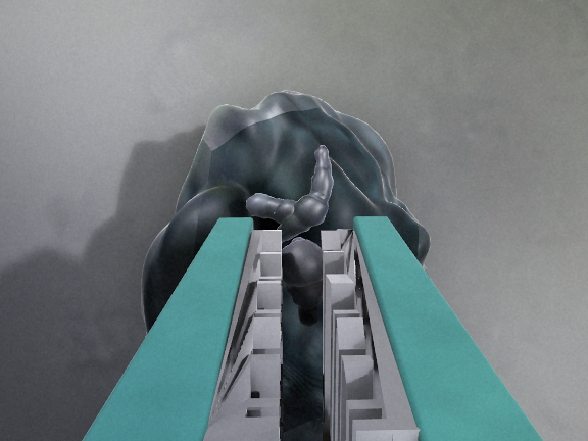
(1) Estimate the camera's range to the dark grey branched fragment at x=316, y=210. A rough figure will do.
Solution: 0.10m
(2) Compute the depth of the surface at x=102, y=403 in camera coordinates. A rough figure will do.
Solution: 0.14m
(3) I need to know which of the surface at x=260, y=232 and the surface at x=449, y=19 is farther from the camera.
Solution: the surface at x=449, y=19
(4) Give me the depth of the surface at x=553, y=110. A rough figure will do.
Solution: 0.16m
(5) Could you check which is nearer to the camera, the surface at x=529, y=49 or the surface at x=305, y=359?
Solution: the surface at x=305, y=359
